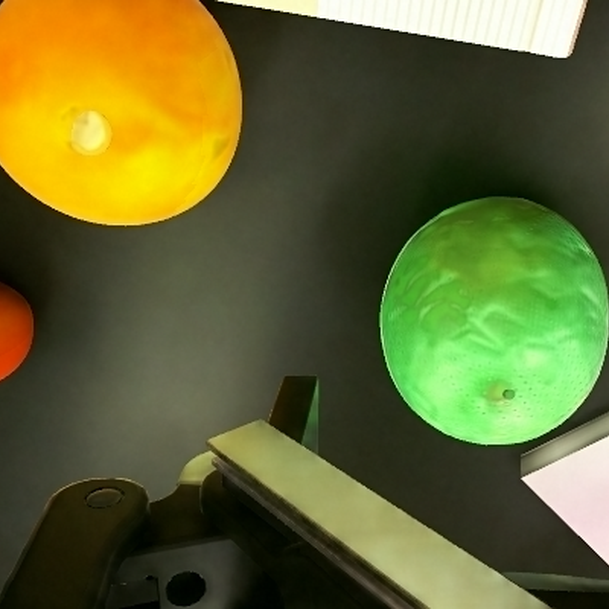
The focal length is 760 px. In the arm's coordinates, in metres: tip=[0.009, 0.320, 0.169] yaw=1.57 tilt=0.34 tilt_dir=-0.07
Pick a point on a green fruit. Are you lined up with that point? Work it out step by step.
Green fruit: at (472, 360)
Going straight down, the gripper lands at: (486, 163)
Offset right in the image ≈ -0.005 m
Offset up in the image ≈ -0.028 m
Image right, in the arm's axes = (cos(yaw), sin(yaw)) = (cos(1.57), sin(1.57)) = (0.001, 1.000)
Image up, in the arm's axes = (-sin(yaw), cos(yaw)) = (-1.000, 0.001)
Move = offset right × image right + offset up × image up = -0.005 × (0.001, 1.000) + (-0.028) × (-1.000, 0.001) = (0.028, -0.005) m
Target = tip + move = (0.009, 0.320) + (0.028, -0.005) = (0.037, 0.315) m
Distance to move = √(0.028² + (-0.005)²) = 0.028 m
Lined up (within 0.02 m)? 0.028 ≥ 0.02, so no
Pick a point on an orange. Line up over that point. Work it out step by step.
Orange: at (124, 84)
Going straight down, the gripper lands at: (486, 163)
Offset right in the image ≈ -0.101 m
Offset up in the image ≈ 0.046 m
Image right, in the arm's axes = (cos(yaw), sin(yaw)) = (cos(1.57), sin(1.57)) = (0.001, 1.000)
Image up, in the arm's axes = (-sin(yaw), cos(yaw)) = (-1.000, 0.001)
Move = offset right × image right + offset up × image up = -0.101 × (0.001, 1.000) + 0.046 × (-1.000, 0.001) = (-0.046, -0.101) m
Target = tip + move = (0.009, 0.320) + (-0.046, -0.101) = (-0.037, 0.219) m
Distance to move = √((-0.046)² + (-0.101)²) = 0.111 m
Lined up before the move (within 0.02 m)? 0.111 ≥ 0.02, so no
